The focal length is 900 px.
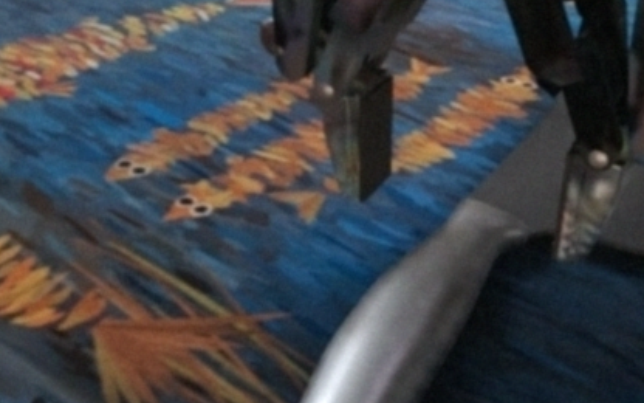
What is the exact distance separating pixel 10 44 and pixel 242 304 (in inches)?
9.10

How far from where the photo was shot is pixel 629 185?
0.31m

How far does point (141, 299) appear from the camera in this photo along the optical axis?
0.909 ft

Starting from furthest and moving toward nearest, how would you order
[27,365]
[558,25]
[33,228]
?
1. [33,228]
2. [27,365]
3. [558,25]

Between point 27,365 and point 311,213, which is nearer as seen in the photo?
point 27,365

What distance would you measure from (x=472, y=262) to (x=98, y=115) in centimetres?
18.5

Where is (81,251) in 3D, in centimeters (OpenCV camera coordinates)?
(-7.7, 1.6, 29.9)

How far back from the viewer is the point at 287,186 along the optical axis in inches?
12.98

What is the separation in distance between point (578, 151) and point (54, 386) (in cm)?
14.4

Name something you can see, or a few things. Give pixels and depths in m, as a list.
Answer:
- knife (434, 298): 0.247 m

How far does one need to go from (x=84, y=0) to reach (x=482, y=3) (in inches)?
8.24

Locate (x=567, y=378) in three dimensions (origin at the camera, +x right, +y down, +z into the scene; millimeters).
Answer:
(68, 49, 242)

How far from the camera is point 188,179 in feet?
1.10

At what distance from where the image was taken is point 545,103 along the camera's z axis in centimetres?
38.4

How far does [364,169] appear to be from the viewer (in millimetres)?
272

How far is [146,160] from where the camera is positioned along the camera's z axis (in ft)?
1.14

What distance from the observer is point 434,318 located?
241 mm

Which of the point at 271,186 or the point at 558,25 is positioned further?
the point at 271,186
